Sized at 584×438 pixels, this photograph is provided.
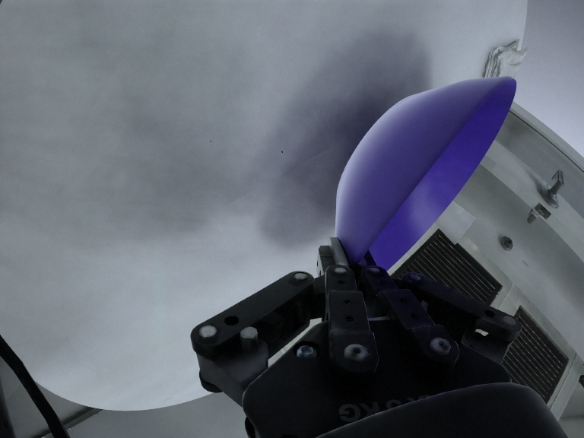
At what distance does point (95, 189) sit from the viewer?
0.104 m

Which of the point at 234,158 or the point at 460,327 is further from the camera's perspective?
the point at 234,158

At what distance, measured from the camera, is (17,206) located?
0.080 m

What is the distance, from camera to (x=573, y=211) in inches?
26.59

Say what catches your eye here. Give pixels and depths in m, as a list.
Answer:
- purple dish (395, 209): 0.116 m
- white towels (509, 55): 0.289 m

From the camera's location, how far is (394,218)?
0.269 meters

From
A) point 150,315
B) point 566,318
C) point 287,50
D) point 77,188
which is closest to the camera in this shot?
point 77,188

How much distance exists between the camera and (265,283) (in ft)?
0.938

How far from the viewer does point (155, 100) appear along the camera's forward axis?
0.098m

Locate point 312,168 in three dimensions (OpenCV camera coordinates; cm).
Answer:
(1.4, -3.5, 20.2)

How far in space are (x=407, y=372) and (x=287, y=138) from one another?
0.134 m

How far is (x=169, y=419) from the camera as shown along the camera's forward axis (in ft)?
2.068

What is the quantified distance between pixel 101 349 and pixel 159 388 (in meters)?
0.181

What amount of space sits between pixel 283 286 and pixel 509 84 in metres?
0.185

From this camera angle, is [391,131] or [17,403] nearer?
[391,131]

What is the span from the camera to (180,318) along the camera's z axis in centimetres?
22.3

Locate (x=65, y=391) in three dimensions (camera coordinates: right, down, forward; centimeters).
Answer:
(-20.5, 15.5, 17.4)

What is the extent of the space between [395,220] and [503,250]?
96.9cm
